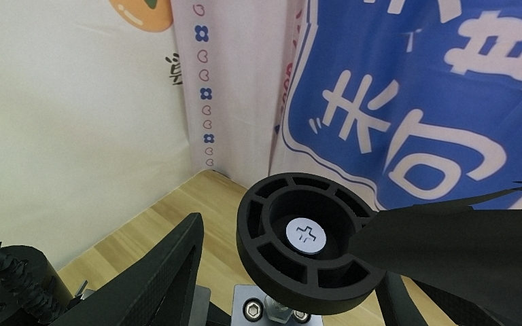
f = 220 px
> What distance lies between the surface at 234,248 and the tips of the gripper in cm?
Approx. 43.4 centimetres.
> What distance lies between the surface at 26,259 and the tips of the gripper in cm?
Approx. 17.1 centimetres.
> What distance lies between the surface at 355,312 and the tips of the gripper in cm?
Approx. 43.2 centimetres.
